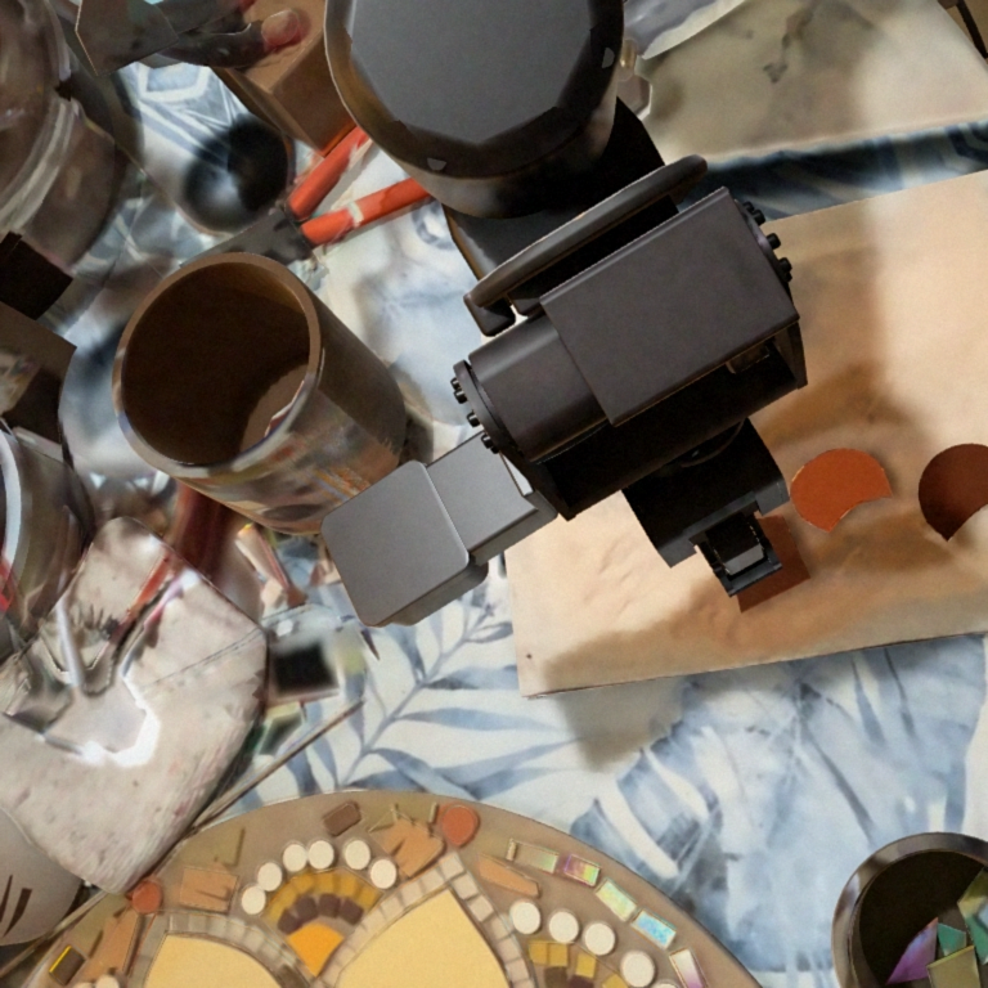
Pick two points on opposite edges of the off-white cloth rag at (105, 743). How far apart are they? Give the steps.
True size ≈ 16.1 cm
Edge pixels: (38, 849), (210, 581)
Size in pixels = √((210 − 38)² + (849 − 581)²) = 318 px
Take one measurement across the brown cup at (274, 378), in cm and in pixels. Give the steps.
True size ≈ 10.9 cm
Edge pixels: (175, 478), (337, 316)
Size in pixels = √((337 − 175)² + (478 − 316)²) = 229 px
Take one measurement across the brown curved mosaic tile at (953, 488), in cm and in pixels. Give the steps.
True size ≈ 4.3 cm
Edge pixels: (953, 446), (953, 537)
Size in pixels = 537 − 446 = 91 px
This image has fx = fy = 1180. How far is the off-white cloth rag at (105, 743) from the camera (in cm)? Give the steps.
Distance = focal length × true size / size in pixels = 1180 × 16.1 / 318 = 59.7 cm
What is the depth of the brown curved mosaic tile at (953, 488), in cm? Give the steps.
Distance = focal length × true size / size in pixels = 1180 × 4.3 / 91 = 55.8 cm
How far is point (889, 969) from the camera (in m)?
0.509
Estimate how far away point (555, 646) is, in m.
0.589
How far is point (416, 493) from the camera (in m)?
0.413
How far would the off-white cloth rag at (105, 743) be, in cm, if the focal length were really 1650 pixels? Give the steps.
Distance = focal length × true size / size in pixels = 1650 × 16.1 / 318 = 83.5 cm
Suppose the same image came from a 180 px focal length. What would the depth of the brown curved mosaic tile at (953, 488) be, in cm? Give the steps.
Distance = focal length × true size / size in pixels = 180 × 4.3 / 91 = 8.5 cm
